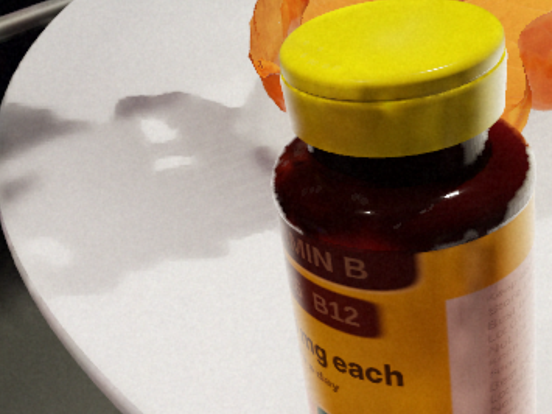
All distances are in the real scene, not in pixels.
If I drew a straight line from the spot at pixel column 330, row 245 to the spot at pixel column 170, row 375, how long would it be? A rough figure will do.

approx. 11 centimeters

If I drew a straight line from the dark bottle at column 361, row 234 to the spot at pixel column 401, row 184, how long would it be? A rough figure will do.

approx. 1 centimeter

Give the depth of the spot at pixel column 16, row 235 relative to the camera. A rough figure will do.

approx. 34 centimeters

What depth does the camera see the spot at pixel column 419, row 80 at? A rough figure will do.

approx. 15 centimeters

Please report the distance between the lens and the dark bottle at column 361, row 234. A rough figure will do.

approx. 16 centimeters

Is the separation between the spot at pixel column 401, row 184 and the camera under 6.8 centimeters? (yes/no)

no

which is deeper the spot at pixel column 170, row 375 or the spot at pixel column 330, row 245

the spot at pixel column 170, row 375

